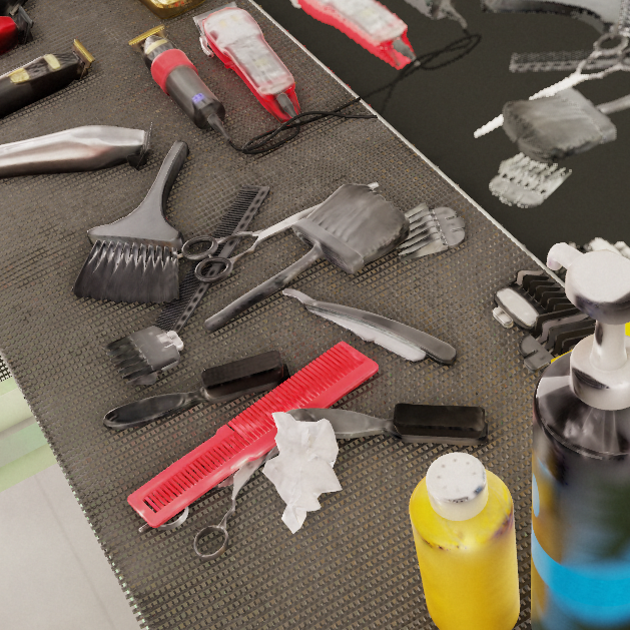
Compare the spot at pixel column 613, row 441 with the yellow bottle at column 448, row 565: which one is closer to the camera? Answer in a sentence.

The nearer one is the spot at pixel column 613, row 441.

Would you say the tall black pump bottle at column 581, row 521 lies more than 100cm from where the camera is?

no

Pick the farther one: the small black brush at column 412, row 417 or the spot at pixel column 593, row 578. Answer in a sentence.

The small black brush at column 412, row 417, it's more distant.

